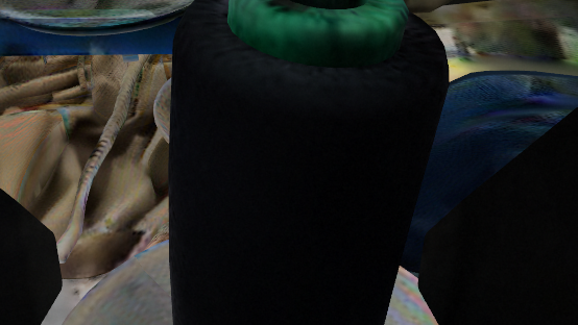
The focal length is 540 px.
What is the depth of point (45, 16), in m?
0.270
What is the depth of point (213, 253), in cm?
8.1
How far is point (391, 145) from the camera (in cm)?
6.7
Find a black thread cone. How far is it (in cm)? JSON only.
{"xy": [282, 163], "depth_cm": 6.7}
